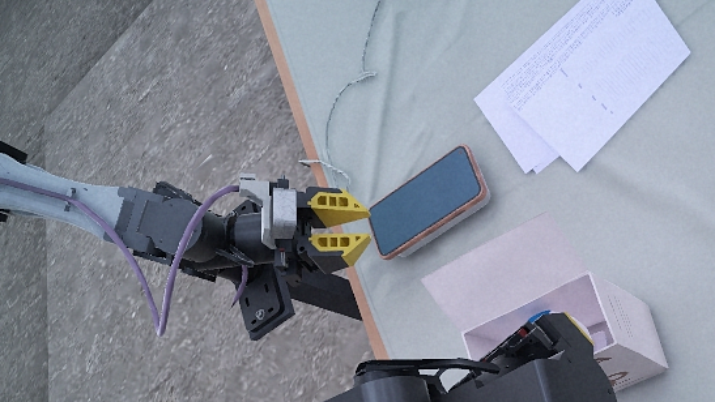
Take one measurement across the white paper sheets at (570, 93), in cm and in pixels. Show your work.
True size ≈ 22.6 cm
Opposite edges: (509, 150), (661, 9)
Apparent size = √((661 - 509)² + (150 - 9)²) = 207 px
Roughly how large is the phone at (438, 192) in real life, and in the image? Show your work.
True size ≈ 16.3 cm
Opposite edges: (372, 236), (478, 167)
Apparent size = √((478 - 372)² + (236 - 167)²) = 126 px
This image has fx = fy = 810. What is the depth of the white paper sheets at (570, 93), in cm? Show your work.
Distance = focal length · true size / apparent size = 810 · 22.6 / 207 = 88.4 cm
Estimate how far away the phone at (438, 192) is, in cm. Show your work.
Distance = focal length · true size / apparent size = 810 · 16.3 / 126 = 104.8 cm
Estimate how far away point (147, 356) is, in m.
2.305
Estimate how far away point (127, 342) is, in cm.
238.9
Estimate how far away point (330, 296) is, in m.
1.301
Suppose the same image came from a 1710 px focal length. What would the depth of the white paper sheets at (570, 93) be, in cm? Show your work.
Distance = focal length · true size / apparent size = 1710 · 22.6 / 207 = 186.7 cm
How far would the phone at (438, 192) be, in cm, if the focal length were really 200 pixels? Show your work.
Distance = focal length · true size / apparent size = 200 · 16.3 / 126 = 25.9 cm
